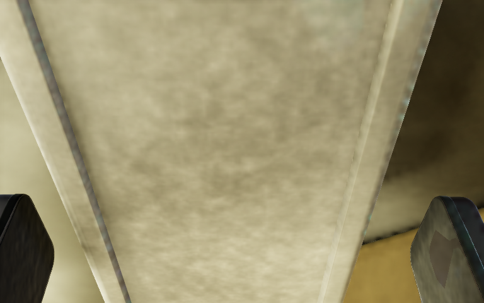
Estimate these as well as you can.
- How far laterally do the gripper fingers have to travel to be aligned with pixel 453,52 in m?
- 0.058 m to the right.
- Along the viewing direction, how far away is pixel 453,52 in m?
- 0.124 m.
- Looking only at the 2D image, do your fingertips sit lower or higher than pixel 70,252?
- Higher.
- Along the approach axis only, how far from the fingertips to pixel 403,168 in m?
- 0.041 m.
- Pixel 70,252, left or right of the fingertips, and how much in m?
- 0.068 m to the left.
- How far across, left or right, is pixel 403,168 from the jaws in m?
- 0.055 m to the right.
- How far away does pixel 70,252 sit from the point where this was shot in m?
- 0.188 m.
